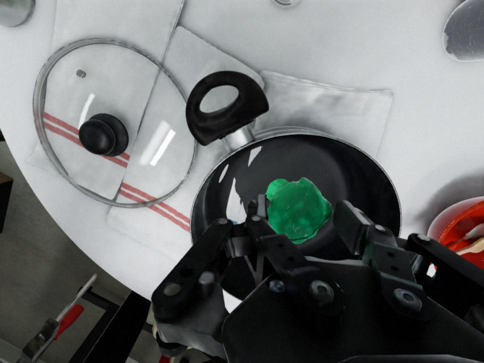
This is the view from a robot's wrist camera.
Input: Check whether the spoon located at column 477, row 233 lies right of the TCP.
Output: Yes.
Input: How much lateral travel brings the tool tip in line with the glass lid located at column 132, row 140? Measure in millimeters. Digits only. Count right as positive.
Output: -209
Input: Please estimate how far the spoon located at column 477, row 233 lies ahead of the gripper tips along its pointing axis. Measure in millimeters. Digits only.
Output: 157
